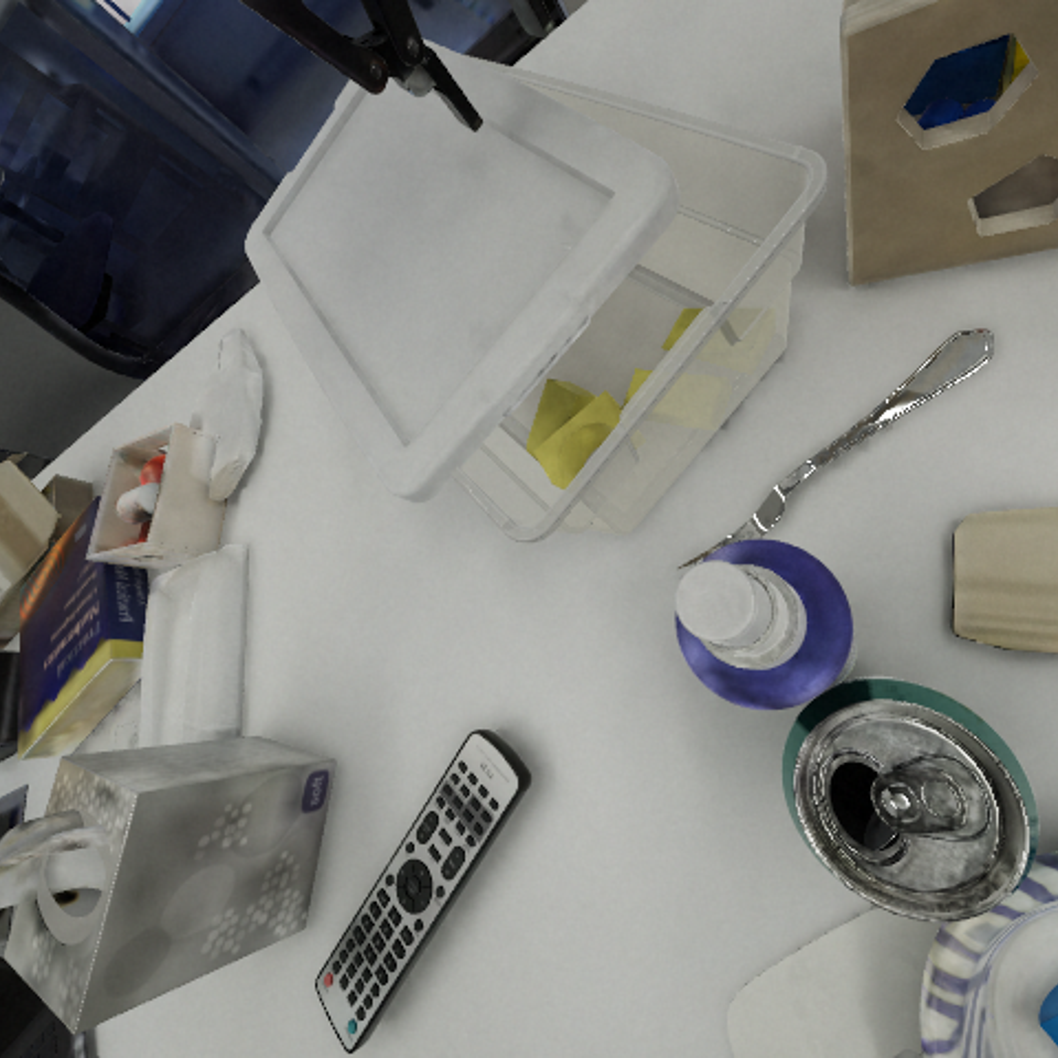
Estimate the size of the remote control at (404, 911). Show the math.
True span ~ 20.8 cm
Edge pixels: (332, 1026), (509, 744)
Span in pixels = sqrt((509 - 332)**2 + (1026 - 744)**2) = 333 px
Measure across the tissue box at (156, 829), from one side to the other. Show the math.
True span ~ 15.4 cm
Edge pixels: (119, 749), (220, 967)
Span in pixels = sqrt((220 - 119)**2 + (967 - 749)**2) = 240 px
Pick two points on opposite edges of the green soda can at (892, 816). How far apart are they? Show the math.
True span ~ 6.0 cm
Edge pixels: (833, 876), (987, 723)
Span in pixels = sqrt((987 - 833)**2 + (876 - 723)**2) = 217 px
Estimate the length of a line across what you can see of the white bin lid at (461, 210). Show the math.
True span ~ 20.1 cm
Edge pixels: (319, 386), (553, 99)
Span in pixels = sqrt((553 - 319)**2 + (386 - 99)**2) = 370 px
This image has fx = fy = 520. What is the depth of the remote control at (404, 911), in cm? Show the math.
Depth = focal length * true span / span in pixels = 520 * 20.8 / 333 = 32.5 cm
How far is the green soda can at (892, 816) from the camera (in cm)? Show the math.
Depth = focal length * true span / span in pixels = 520 * 6.0 / 217 = 14.4 cm
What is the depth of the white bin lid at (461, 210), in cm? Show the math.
Depth = focal length * true span / span in pixels = 520 * 20.1 / 370 = 28.2 cm
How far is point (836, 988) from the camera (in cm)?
23.1
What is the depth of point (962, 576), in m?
0.240
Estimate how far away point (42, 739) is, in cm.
55.3
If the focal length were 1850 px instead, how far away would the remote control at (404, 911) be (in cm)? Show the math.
Depth = focal length * true span / span in pixels = 1850 * 20.8 / 333 = 115.6 cm
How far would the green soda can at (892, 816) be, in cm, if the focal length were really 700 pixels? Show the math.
Depth = focal length * true span / span in pixels = 700 * 6.0 / 217 = 19.4 cm
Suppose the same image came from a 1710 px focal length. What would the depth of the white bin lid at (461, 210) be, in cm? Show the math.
Depth = focal length * true span / span in pixels = 1710 * 20.1 / 370 = 92.9 cm
